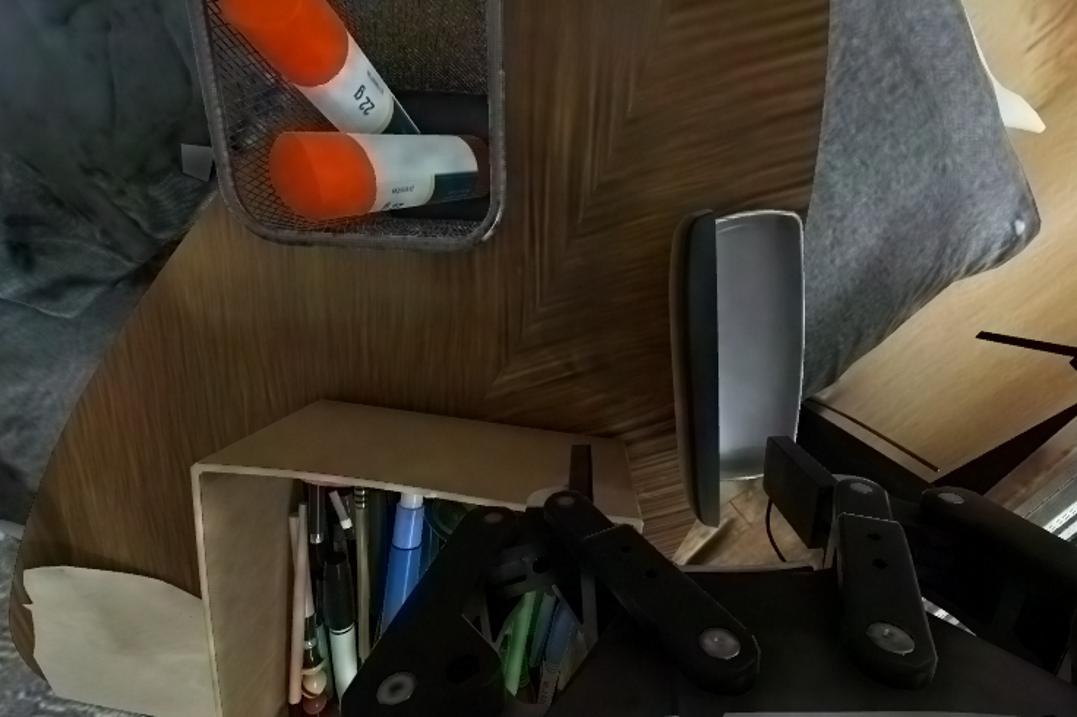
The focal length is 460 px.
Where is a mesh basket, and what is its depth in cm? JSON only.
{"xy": [430, 117], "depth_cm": 24.6}
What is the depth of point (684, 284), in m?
0.206
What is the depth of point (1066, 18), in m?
1.010
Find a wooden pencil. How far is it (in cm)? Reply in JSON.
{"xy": [300, 602], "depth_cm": 28.3}
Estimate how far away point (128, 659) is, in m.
0.361
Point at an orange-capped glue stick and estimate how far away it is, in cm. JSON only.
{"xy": [359, 104], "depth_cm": 18.5}
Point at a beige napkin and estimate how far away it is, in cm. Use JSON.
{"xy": [147, 650], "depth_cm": 35.9}
